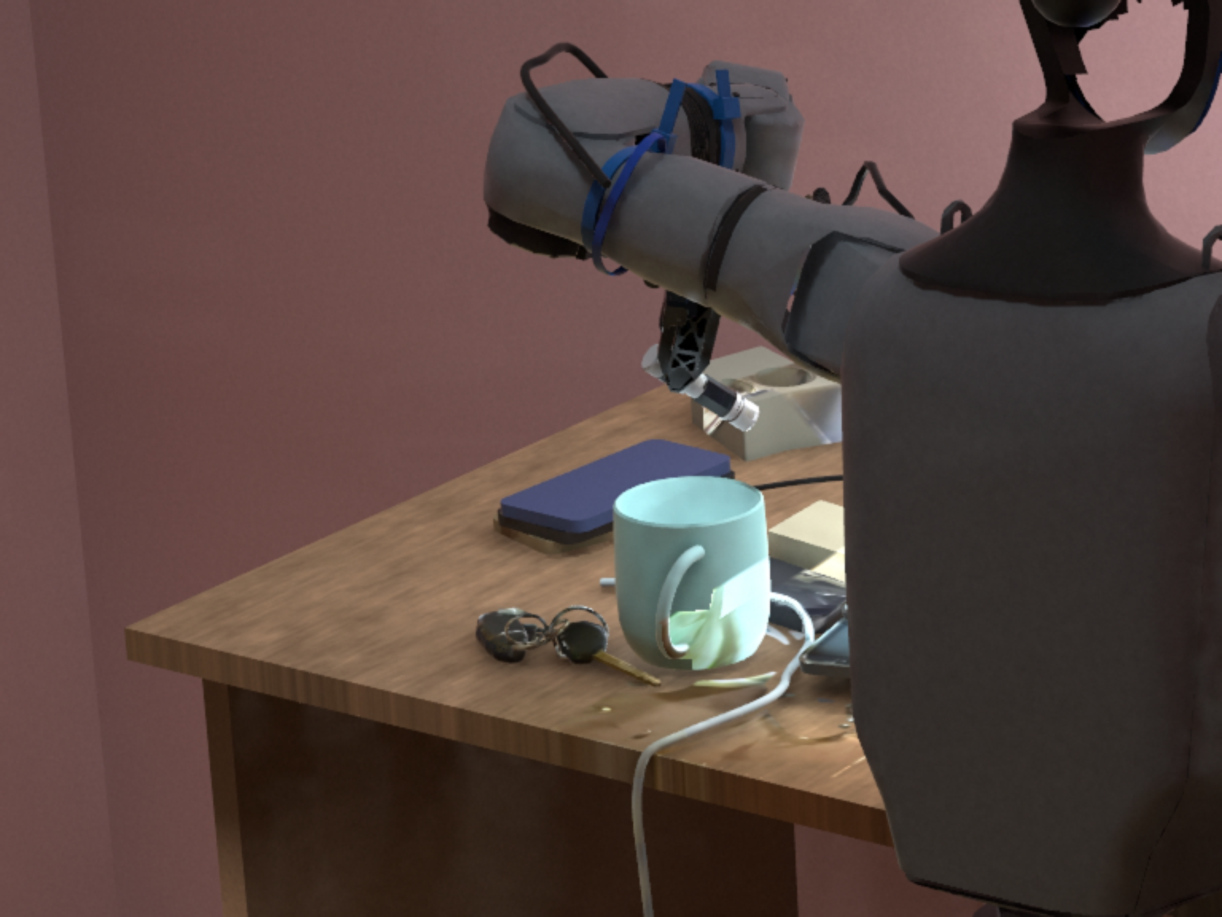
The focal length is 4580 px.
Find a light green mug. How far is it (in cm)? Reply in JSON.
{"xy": [667, 569], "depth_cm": 251.5}
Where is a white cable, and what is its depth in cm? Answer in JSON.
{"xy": [809, 623], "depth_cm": 257.1}
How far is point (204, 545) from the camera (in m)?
3.634
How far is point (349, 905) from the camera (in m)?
2.803
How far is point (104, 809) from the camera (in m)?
3.807
